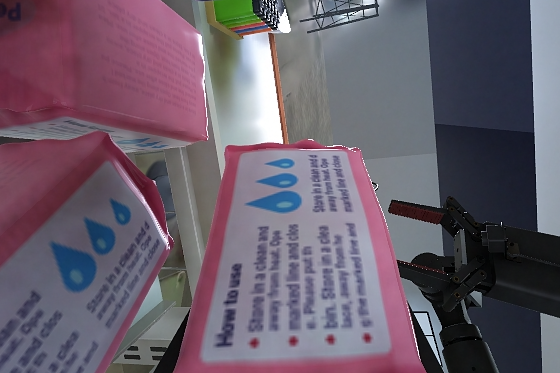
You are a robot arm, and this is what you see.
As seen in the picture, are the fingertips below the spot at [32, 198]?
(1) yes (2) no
1
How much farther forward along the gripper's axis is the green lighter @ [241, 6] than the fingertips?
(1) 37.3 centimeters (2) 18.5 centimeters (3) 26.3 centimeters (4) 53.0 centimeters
3
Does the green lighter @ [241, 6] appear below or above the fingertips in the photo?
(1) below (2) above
2
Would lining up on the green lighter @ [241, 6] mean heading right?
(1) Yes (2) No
2
